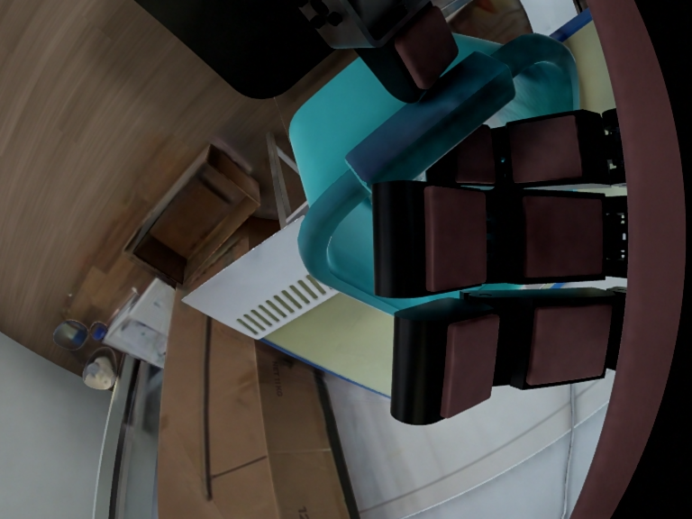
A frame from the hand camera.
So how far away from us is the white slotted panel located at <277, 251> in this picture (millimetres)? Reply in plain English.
About 364 mm from the camera.
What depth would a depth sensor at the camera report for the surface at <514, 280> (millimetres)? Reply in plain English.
Estimated at 92 mm.
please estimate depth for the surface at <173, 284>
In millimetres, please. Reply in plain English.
I'd estimate 1202 mm.
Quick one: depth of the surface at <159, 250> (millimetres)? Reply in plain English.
Estimated at 1059 mm.
